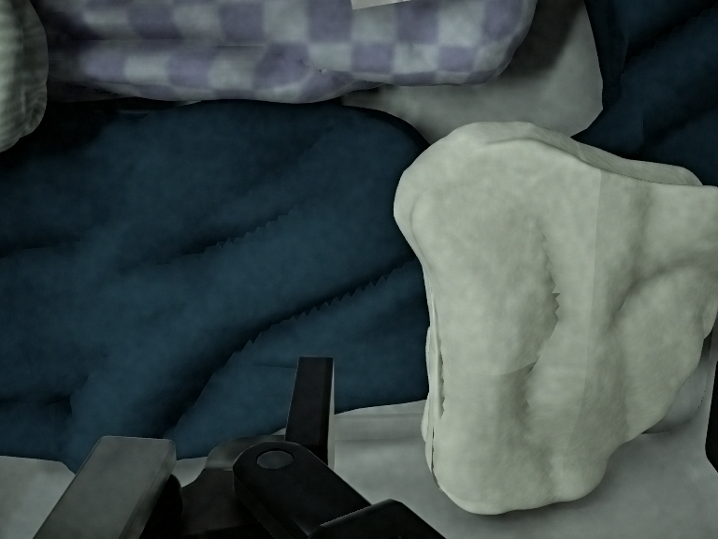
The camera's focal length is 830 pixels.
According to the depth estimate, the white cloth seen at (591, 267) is 0.256 m from the camera.
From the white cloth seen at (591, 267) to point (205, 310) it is 0.131 m.
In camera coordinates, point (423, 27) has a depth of 0.254 m.
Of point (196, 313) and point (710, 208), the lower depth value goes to point (710, 208).
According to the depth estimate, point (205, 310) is 0.291 m from the camera.
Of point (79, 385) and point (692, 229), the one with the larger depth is point (79, 385).
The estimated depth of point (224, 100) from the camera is 0.284 m.
